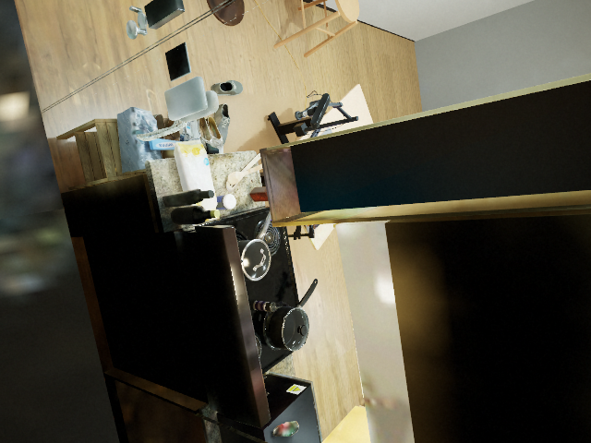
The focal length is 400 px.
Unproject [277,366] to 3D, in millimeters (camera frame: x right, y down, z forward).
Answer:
(-93, 749, 2056)

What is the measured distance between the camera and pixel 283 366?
209.4 cm

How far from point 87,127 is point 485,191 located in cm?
178.3

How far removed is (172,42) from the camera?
8.707ft

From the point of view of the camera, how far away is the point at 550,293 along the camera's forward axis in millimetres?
771

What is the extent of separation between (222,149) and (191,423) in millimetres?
1706

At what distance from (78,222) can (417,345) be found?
1.767 metres

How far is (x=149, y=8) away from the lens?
4.461 feet

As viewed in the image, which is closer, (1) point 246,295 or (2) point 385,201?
(2) point 385,201

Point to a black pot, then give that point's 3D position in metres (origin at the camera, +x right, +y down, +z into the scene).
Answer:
[279, 319], at (-0.077, 0.467, 1.896)

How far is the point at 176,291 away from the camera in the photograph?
1670mm

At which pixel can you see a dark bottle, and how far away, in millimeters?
(192, 217), 1518 millimeters

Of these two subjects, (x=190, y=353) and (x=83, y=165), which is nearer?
(x=190, y=353)

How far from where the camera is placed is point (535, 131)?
760 mm

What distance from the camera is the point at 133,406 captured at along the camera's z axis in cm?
221.2

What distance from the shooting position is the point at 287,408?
5.504 ft

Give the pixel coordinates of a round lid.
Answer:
(252,258)

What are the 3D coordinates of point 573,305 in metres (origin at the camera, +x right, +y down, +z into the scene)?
(0.524, 0.157, 0.751)

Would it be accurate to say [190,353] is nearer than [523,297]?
No

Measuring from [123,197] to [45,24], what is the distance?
113.6cm
